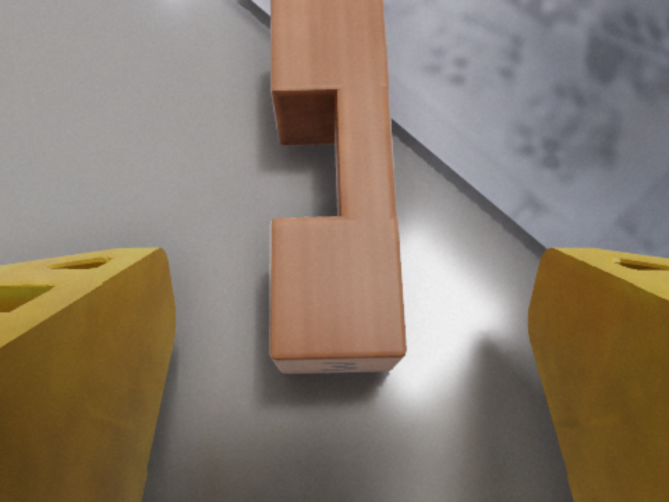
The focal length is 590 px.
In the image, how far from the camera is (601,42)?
11.7 centimetres

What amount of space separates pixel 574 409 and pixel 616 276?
0.76 inches

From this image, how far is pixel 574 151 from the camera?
0.109 metres

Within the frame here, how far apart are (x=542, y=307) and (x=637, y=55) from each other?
0.066m

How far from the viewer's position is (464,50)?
11.6 cm

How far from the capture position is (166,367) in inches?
3.21

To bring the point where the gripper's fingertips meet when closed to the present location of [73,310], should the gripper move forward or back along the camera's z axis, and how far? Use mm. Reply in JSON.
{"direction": "back", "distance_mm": 31}

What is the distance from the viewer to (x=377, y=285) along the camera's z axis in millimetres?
82

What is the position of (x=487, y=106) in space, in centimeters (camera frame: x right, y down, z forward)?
(2.9, -2.7, 11.2)

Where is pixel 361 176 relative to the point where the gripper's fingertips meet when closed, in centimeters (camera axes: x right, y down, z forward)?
(0.2, -1.5, 0.5)

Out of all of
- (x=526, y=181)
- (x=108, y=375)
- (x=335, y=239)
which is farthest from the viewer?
(x=526, y=181)

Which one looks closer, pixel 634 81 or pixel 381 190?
pixel 381 190

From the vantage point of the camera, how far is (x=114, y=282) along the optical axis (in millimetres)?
62

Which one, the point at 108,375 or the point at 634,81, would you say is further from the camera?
the point at 634,81

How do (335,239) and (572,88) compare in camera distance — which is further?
(572,88)

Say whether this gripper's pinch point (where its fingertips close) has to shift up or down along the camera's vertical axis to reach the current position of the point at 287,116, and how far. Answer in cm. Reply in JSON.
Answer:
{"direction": "up", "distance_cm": 2.7}

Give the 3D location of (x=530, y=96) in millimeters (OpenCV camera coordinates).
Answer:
(37, -29, 113)

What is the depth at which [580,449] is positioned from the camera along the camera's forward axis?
0.233 ft

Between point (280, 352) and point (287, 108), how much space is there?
0.133 ft

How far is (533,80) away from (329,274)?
0.061 m

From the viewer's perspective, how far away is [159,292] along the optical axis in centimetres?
7.7

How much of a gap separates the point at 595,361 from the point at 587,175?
5.1 cm

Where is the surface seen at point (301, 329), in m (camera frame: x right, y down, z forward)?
(-0.004, 0.011, 0.080)

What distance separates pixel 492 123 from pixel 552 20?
2.7 cm

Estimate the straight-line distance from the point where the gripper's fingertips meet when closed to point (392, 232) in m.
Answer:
0.010

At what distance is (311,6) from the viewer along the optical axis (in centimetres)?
9.6

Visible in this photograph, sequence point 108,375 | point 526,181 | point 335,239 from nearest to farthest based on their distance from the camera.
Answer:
1. point 108,375
2. point 335,239
3. point 526,181
